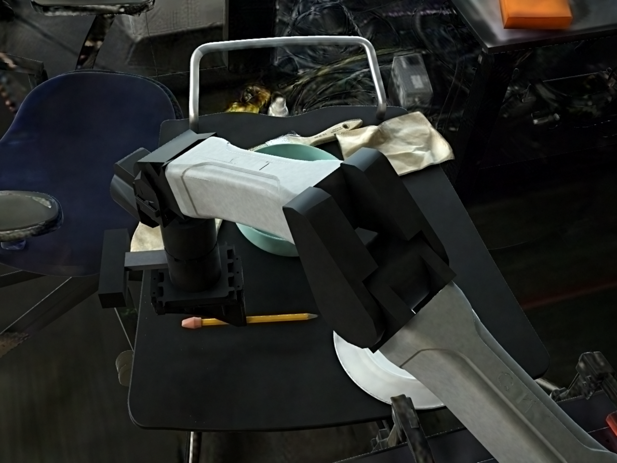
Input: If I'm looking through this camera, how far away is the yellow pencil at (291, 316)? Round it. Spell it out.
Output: Ninety-five centimetres.
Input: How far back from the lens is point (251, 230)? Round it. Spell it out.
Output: Ninety-eight centimetres.
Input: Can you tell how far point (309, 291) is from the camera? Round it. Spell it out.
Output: One hundred one centimetres.
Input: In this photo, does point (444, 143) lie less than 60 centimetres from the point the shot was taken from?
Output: Nope.
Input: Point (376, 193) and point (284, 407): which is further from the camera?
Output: Point (284, 407).
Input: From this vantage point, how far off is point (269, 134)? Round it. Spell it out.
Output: One hundred eighteen centimetres.
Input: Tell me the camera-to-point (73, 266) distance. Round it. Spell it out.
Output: One hundred twenty-five centimetres.
